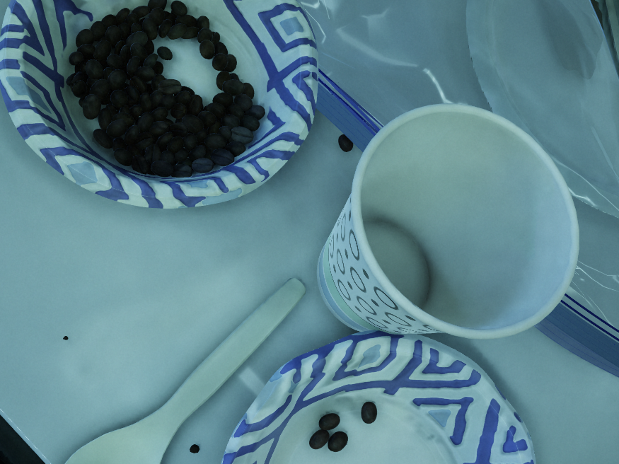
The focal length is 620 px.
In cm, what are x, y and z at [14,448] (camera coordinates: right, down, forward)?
(-15.4, 11.3, 32.6)

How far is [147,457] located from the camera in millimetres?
279

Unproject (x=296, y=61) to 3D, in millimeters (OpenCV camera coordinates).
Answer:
(-7, -88, 318)

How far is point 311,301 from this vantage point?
0.321 meters

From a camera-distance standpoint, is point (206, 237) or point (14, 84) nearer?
point (14, 84)

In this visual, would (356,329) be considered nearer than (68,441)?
No

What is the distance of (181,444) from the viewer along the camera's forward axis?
28.9 centimetres

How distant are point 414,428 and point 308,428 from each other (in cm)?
5.4

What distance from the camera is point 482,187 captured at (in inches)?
10.70

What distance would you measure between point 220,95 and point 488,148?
0.145 metres

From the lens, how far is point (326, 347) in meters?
0.279

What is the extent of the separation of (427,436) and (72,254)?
0.197 m

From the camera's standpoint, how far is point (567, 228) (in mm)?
234

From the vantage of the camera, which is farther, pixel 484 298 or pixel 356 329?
pixel 356 329

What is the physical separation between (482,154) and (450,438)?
14.4 centimetres

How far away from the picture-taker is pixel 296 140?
0.300m

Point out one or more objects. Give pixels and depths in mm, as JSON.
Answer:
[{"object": "white plastic spoon", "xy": [153, 435], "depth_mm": 281}, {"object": "patterned paper cup", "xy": [482, 193], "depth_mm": 274}]

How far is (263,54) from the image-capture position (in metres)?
0.339
